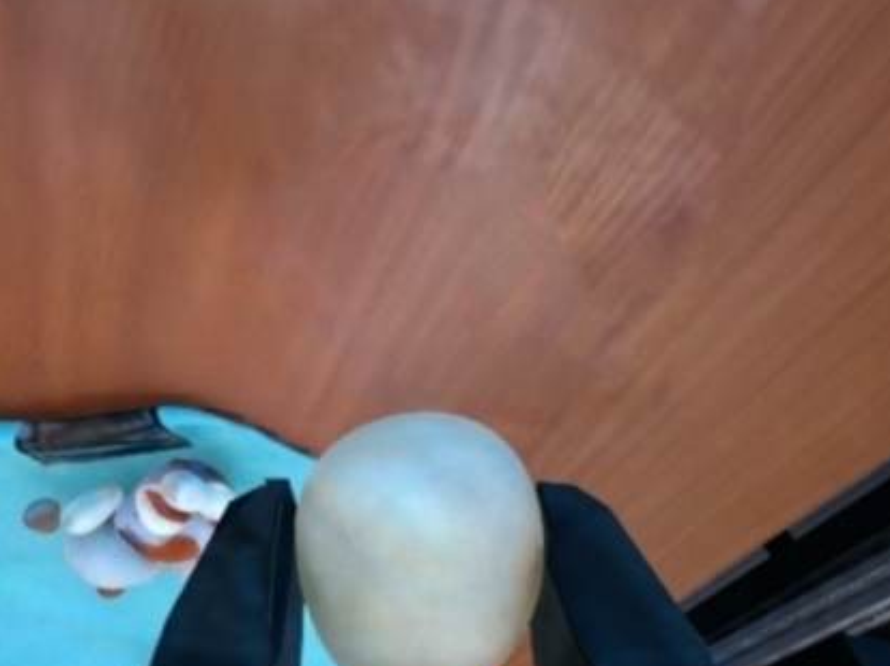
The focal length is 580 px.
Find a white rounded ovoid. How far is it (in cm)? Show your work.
Position in the image: (439, 606)
Opposite edges: (297, 558), (543, 558)
Apparent size = 543 - 297 = 246 px
Actual size ≈ 3.8 cm
Depth = focal length · actual size / apparent size = 580 · 3.8 / 246 = 9.0 cm
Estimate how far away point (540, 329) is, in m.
0.162
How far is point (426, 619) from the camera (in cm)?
8.4
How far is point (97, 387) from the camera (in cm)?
17.6
